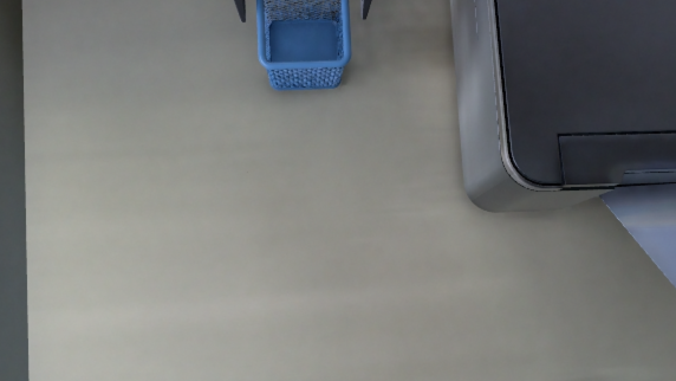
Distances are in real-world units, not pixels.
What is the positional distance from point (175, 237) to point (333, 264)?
5.85 inches

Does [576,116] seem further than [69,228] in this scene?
No

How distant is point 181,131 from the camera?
795 millimetres

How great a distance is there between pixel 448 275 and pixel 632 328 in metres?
0.182

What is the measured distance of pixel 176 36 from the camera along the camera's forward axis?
2.645ft

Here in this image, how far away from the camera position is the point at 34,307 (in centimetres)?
77.0

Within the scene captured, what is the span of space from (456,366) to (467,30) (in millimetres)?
306

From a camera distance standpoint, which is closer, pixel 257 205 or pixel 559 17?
pixel 559 17

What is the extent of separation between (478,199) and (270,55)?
0.238 m

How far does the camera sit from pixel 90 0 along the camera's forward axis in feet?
2.649

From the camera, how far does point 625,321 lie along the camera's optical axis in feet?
2.584

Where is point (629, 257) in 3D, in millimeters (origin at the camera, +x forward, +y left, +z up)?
(795, -278, -64)

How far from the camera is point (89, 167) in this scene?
31.01 inches

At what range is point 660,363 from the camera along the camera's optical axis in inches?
30.86

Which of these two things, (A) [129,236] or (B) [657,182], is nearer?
(B) [657,182]

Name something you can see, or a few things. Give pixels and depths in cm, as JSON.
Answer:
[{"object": "blue mesh pen holder", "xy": [292, 68], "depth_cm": 70.6}]

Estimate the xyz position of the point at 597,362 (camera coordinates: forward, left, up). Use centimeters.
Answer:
(78.2, -24.3, -16.1)

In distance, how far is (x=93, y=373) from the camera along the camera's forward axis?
765 millimetres
